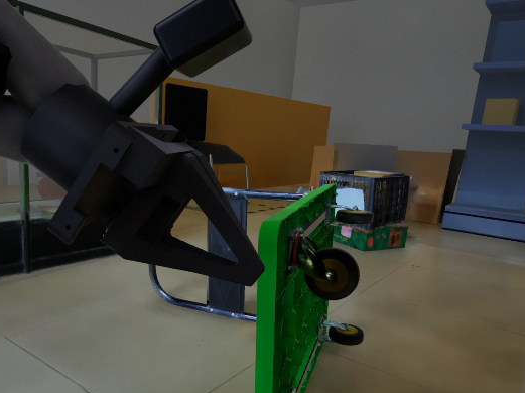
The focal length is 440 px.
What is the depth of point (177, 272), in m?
1.923
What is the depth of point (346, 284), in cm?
75.9
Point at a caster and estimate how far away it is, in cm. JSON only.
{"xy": [324, 268], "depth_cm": 76.2}
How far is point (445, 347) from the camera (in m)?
1.373
